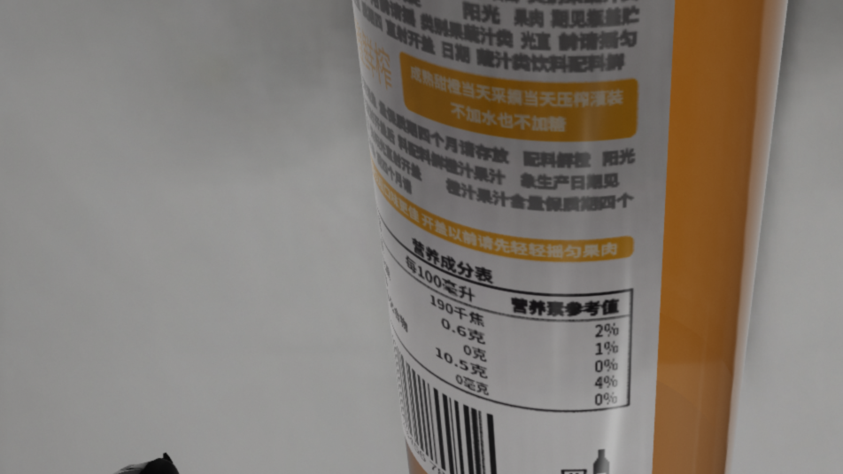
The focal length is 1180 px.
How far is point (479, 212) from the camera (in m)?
0.136
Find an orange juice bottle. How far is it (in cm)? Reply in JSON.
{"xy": [578, 133], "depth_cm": 12.7}
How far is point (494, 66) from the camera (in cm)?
12.4
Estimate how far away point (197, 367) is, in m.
0.229
